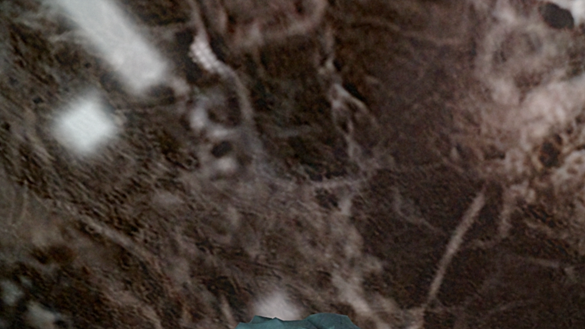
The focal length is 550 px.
In this picture, how far from the camera is point (84, 155)? Answer in m. Reply in plain English.
Answer:
The depth at point (84, 155) is 0.159 m.
Checking: how far is point (529, 47) from my camera right now? Answer in m. Reply in plain English.
Answer:
The depth at point (529, 47) is 0.144 m.
Need depth of point (440, 210) from the camera. Answer in m. Reply in plain English.
Answer:
Along the camera's viewing axis, point (440, 210) is 0.167 m out.
Looking at this photo, what's the depth of point (217, 138)? Answer in m. Reply in plain English.
Answer:
The z-distance from the camera to point (217, 138) is 0.156 m.
How far off is point (343, 187) from whoever took this picture? Answer in m. Reply in plain English.
Answer:
Relative to the camera, point (343, 187) sits at a depth of 0.163 m.
